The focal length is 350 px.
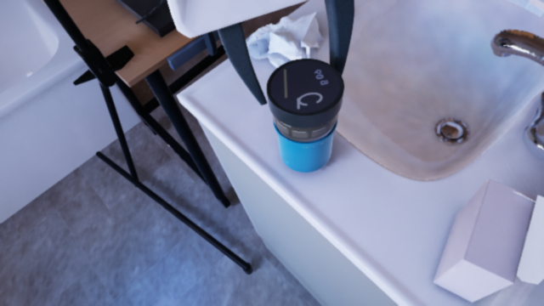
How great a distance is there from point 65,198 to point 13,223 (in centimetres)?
21.0

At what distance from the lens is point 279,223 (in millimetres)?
646

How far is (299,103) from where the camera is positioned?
33.1 cm

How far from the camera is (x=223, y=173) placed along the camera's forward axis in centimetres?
134.7

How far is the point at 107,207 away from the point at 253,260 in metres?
0.61

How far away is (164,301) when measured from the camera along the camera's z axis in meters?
1.13

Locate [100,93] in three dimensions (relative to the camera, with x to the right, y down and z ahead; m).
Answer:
(-0.648, -0.223, 1.314)

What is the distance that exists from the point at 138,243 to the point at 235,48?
109.9 cm

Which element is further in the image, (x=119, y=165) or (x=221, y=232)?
(x=119, y=165)

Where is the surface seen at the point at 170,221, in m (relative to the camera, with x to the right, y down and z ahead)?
(-0.372, 0.250, 1.271)

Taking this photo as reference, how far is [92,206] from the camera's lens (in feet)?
4.40

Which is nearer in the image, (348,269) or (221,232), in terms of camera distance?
(348,269)

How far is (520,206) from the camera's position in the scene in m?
0.30

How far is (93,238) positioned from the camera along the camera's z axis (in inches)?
50.08

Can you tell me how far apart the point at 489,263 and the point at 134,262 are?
3.851 ft

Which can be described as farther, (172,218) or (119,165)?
(119,165)

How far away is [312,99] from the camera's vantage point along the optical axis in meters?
0.33
